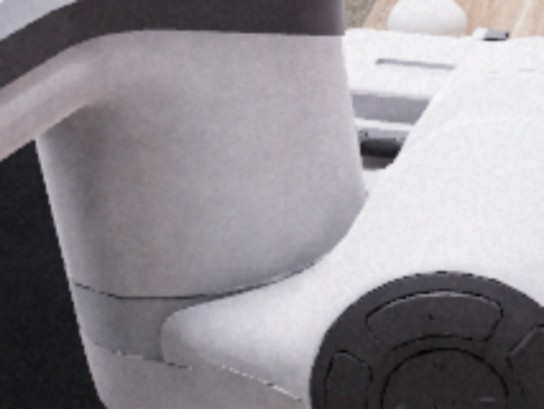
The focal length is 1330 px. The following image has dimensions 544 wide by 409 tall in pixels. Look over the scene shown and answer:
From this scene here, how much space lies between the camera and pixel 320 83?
1.242 ft

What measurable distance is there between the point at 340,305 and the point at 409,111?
17.7cm

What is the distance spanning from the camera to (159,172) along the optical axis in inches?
14.45

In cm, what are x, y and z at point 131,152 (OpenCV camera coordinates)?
(-3.8, -1.4, 36.7)

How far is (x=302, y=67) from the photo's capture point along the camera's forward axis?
37.2 cm

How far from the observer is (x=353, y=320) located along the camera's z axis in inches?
12.95

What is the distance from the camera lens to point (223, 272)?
377 mm

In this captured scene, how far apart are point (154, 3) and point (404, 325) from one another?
104 mm

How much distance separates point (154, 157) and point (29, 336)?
0.835 metres

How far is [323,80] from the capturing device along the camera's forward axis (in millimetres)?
380

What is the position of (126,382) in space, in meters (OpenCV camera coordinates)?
(-0.042, 0.052, 0.403)

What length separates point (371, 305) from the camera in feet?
1.072

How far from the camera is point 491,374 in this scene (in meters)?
0.326

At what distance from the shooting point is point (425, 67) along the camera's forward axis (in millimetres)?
522

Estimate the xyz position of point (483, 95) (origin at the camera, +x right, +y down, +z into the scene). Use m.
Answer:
(0.068, -0.035, 0.420)
